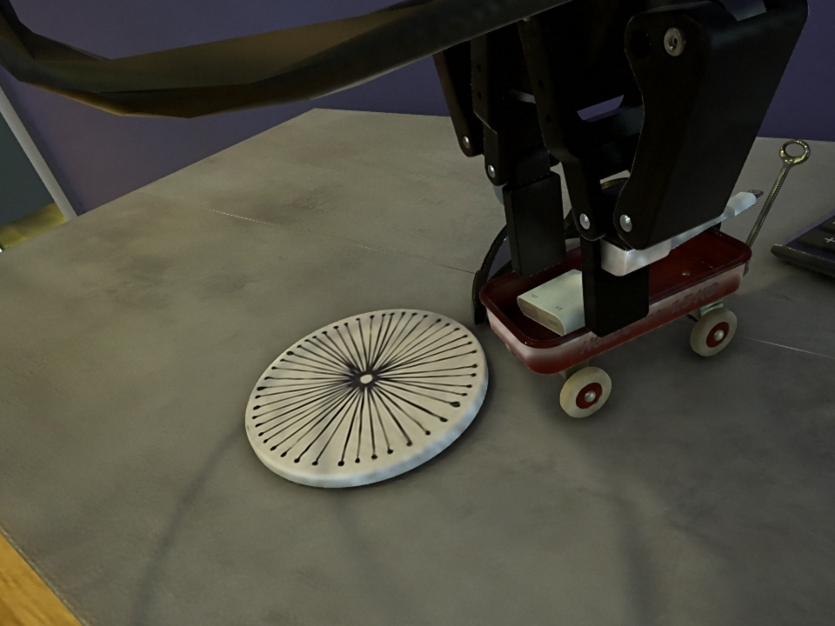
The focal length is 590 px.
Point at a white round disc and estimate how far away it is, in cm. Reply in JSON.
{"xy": [382, 396], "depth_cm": 24.2}
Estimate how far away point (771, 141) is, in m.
0.404
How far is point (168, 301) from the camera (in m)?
0.353
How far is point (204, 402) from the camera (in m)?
0.270
